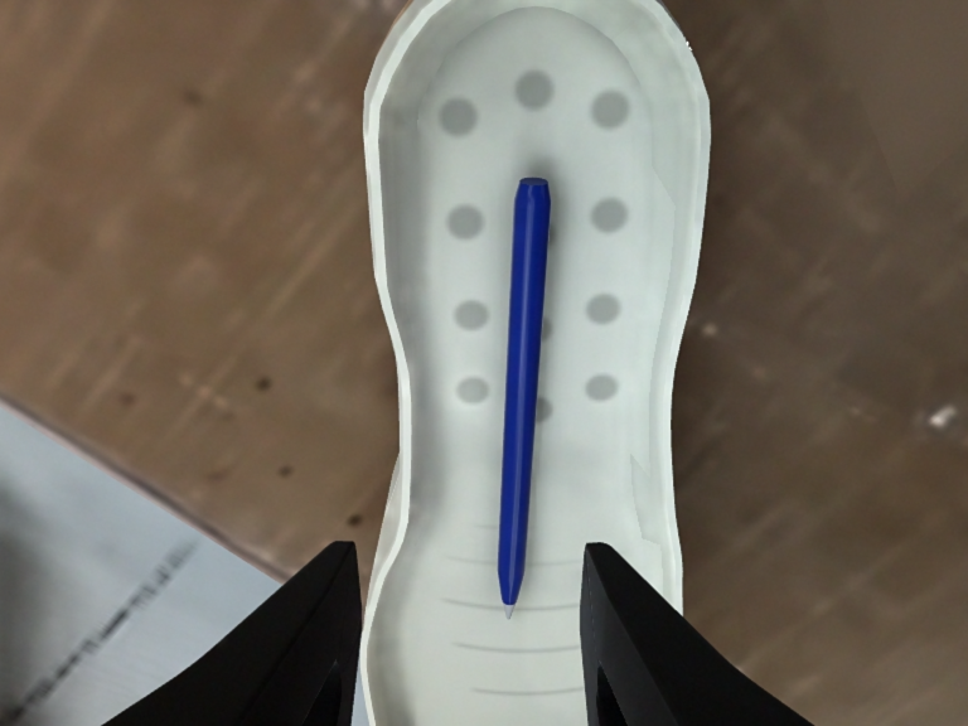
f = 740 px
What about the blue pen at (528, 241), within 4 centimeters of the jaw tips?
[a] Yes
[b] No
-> b
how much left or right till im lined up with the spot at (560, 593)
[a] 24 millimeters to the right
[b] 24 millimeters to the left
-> a
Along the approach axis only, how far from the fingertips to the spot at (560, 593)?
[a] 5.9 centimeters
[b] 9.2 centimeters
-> b
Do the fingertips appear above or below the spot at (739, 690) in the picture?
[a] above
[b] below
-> a
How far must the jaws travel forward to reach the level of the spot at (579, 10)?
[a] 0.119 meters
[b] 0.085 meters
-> b
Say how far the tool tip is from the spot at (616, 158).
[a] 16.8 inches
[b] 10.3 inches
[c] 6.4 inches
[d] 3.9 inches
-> d
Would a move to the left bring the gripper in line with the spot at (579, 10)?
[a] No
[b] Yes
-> a
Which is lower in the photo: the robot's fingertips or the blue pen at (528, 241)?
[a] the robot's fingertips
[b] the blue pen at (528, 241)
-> a
